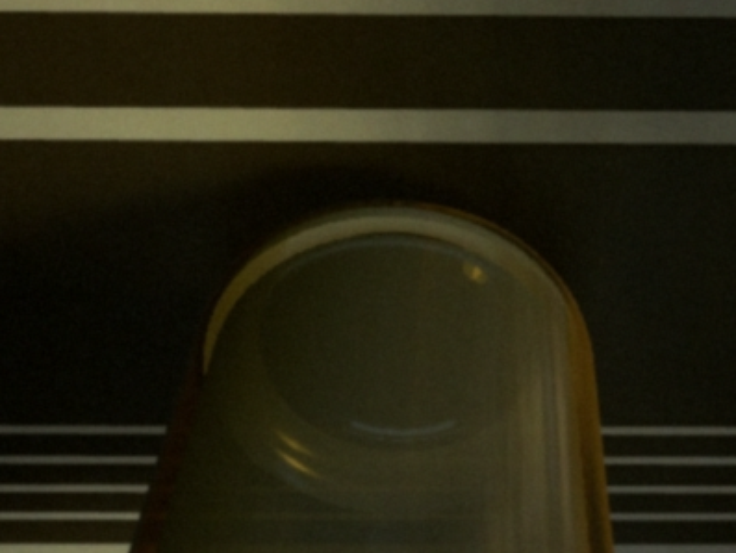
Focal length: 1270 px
| larger camera distance the point at (73, 147) or the point at (112, 479) | the point at (112, 479) |
| distance from the point at (112, 479) to the point at (368, 171) | 2.3 inches |
| Euclidean the point at (514, 169)–the point at (15, 77) | 2.1 inches |
| the point at (15, 77) observed depth | 5.4 inches |
| measured depth of the point at (514, 169) | 5.5 inches |
| the point at (712, 425) z distance from camera | 6.2 inches |
| sensor-to-point at (264, 26) distance | 5.2 inches |
